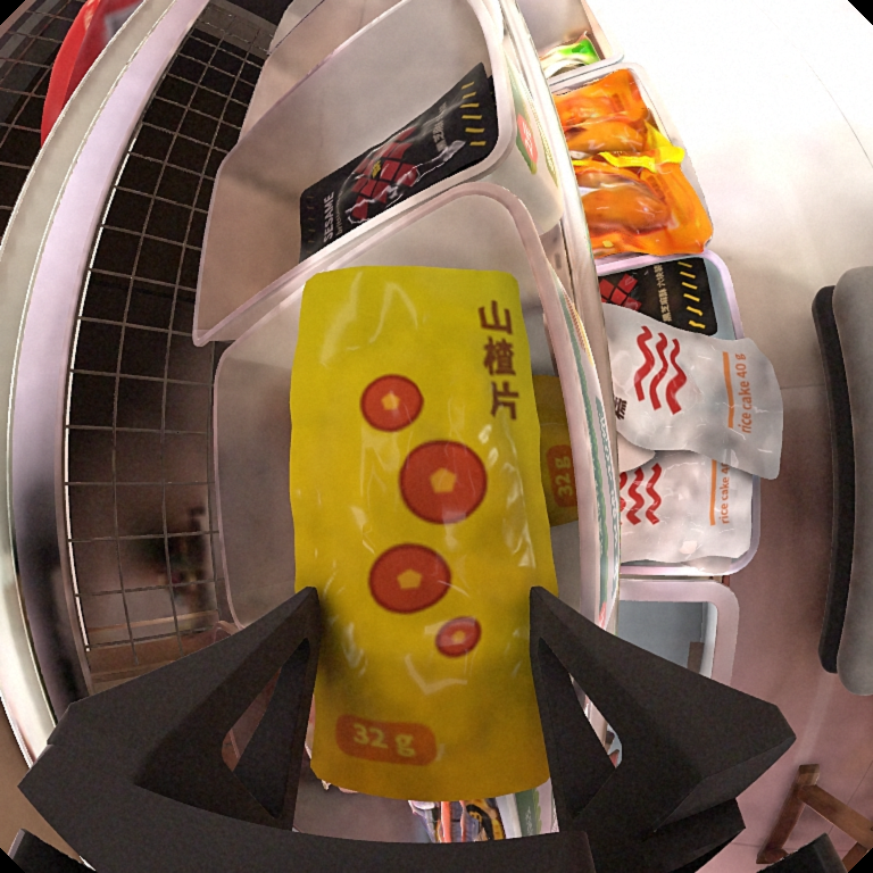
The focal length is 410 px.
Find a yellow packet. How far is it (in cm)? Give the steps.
Pixel: (433, 437)
Edges: (294, 539), (550, 526)
Apparent size = sqrt((550 - 294)^2 + (539 - 526)^2) = 256 px
True size ≈ 7.5 cm
Depth = focal length * true size / apparent size = 410 * 7.5 / 256 = 12.0 cm
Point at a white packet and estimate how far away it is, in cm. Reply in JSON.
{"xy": [662, 413], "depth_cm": 27.9}
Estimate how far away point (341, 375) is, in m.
0.12
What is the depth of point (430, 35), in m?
0.20
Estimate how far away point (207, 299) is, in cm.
30.3
